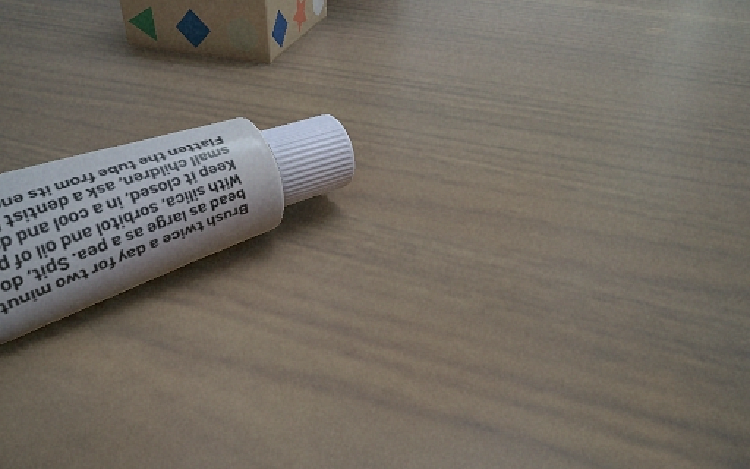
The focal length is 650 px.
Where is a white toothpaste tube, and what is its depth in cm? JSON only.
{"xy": [72, 207], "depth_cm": 11.2}
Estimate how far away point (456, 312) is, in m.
0.121
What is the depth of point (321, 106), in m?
0.195
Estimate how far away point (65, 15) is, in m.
0.263
